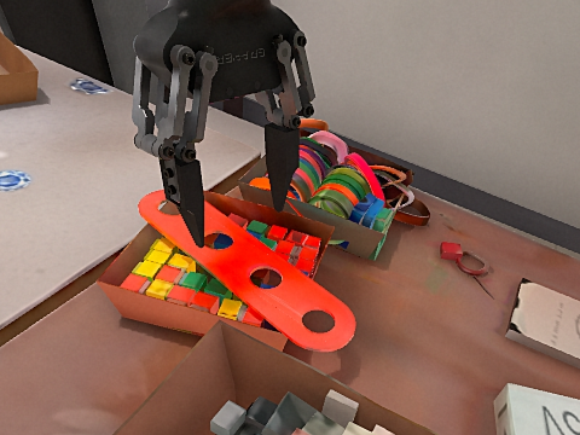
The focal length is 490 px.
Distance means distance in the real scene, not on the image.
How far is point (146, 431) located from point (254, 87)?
193 mm

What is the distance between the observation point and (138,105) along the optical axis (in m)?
0.279

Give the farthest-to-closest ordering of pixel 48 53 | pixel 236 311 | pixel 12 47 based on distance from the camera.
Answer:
pixel 48 53 → pixel 12 47 → pixel 236 311

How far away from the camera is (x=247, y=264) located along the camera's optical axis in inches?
13.97

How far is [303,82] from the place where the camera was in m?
0.319

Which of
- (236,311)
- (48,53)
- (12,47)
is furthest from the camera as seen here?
(48,53)

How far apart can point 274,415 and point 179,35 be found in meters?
0.188

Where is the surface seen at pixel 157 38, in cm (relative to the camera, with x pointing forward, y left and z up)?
(25.9, 5.9, 8.0)

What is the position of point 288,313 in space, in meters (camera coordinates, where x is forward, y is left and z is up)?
(0.322, 0.000, -0.066)

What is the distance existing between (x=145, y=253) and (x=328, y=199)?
0.506 feet

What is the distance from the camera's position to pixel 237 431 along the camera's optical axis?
246 millimetres

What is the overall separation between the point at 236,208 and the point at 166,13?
0.186m

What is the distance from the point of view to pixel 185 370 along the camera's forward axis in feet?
0.822

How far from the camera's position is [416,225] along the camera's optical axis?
1.633 feet

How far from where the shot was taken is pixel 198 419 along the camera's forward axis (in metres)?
0.265

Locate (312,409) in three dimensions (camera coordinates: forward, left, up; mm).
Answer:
(246, -12, -103)

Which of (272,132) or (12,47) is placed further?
(12,47)

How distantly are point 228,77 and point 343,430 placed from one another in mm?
195

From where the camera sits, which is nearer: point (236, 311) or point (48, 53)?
point (236, 311)

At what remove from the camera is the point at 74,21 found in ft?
2.845

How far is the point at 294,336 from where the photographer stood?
306mm

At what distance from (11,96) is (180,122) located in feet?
1.376
